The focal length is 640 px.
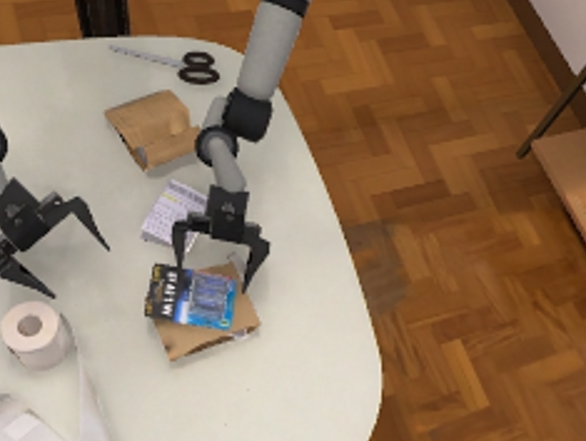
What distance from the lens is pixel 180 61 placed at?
1.219m

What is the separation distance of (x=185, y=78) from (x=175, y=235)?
42.4 cm

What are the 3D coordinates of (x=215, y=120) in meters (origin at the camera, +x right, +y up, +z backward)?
(-0.104, 0.134, -0.891)

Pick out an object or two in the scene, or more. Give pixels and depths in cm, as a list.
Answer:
- battery blister pack (183, 305): 93.5 cm
- white label roll (38, 325): 90.6 cm
- folded brown cardboard (143, 115): 110.9 cm

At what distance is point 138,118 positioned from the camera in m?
1.105

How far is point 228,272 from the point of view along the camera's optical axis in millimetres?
989

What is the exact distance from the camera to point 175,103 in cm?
113.2

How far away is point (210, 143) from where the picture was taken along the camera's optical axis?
2.855 ft

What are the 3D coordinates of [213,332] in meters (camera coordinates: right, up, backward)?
(-0.115, -0.164, -0.927)

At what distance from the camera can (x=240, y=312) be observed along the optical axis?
0.958 m

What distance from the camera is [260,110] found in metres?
0.884

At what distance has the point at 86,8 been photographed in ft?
4.463
